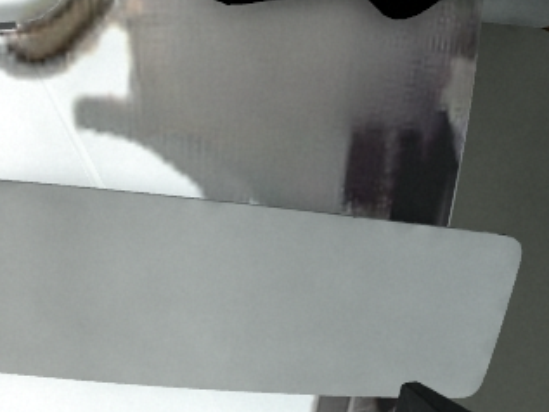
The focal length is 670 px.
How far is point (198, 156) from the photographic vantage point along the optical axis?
0.201 meters

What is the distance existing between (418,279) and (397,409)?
0.408 feet

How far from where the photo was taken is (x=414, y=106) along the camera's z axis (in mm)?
209

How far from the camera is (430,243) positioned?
230 millimetres

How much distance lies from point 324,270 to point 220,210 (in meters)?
0.044

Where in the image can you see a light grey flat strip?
[364,309]

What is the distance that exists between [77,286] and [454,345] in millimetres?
147

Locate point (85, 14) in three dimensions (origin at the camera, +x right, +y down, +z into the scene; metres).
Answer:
(-0.051, -0.054, 0.175)

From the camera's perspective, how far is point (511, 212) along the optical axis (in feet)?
3.865

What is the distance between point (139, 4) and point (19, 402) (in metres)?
0.153

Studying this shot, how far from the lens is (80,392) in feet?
0.764

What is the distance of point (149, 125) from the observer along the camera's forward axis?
0.194 metres

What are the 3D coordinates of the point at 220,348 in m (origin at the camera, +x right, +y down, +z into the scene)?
(-0.019, 0.051, 0.233)

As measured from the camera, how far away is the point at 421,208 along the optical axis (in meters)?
0.226

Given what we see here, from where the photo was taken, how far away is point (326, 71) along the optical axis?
198 mm
